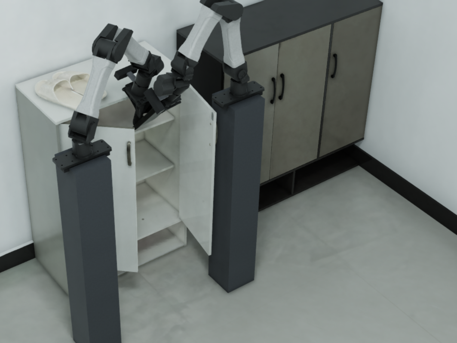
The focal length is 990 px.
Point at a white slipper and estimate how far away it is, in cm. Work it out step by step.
Position in the image: (53, 89)
Opposite edges: (54, 102), (63, 79)
Size in the image = √((63 − 54)² + (102 − 79)²) = 25 px
True size ≈ 9.8 cm
Distance = focal length × true size / size in the image = 990 × 9.8 / 25 = 388.1 cm
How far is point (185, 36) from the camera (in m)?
4.08
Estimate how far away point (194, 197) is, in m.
4.06
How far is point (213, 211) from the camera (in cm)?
399.7
